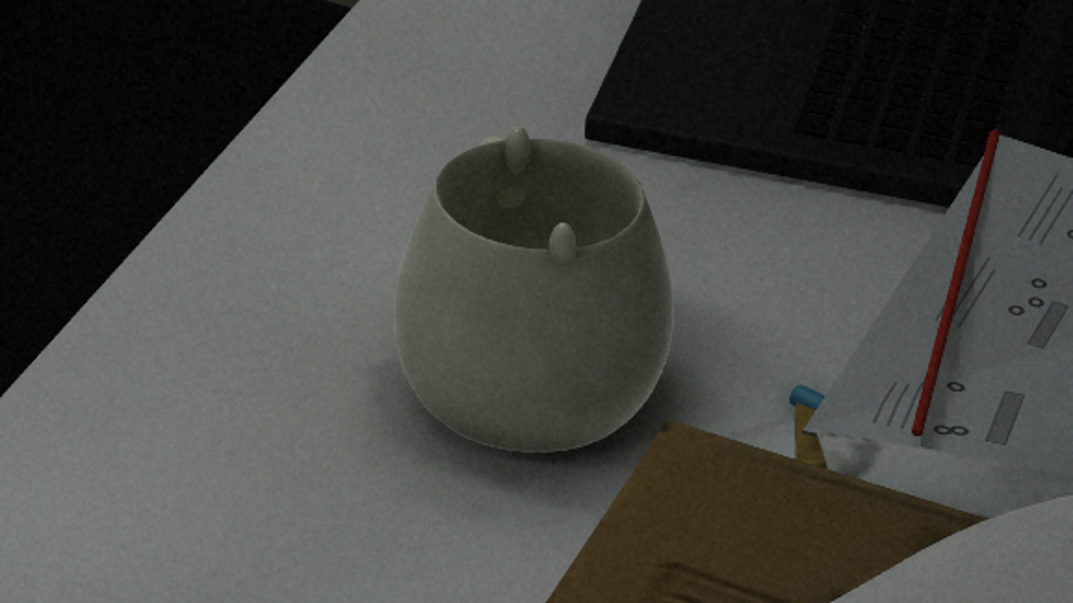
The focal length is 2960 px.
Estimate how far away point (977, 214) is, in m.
1.25
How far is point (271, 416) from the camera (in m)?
1.27
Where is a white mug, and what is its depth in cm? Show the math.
Location: (509, 323)
Edge pixels: (492, 447), (583, 146)
Apparent span = sqrt((583 - 492)^2 + (447 - 146)^2) = 314 px
Physical span ≈ 13.4 cm
Depth = focal length * physical span / apparent span = 2960 * 13.4 / 314 = 126.3 cm
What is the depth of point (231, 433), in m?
1.26
